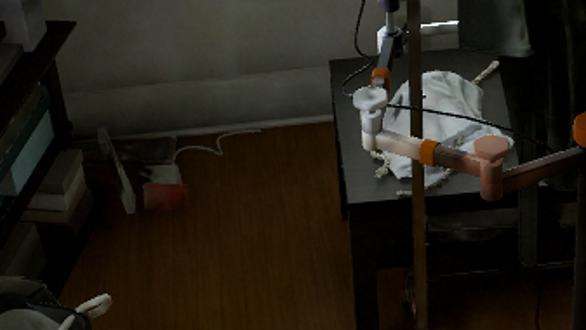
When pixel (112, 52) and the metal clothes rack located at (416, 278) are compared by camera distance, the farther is pixel (112, 52).
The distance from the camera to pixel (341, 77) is 3.05m.
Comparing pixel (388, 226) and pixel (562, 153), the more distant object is pixel (388, 226).
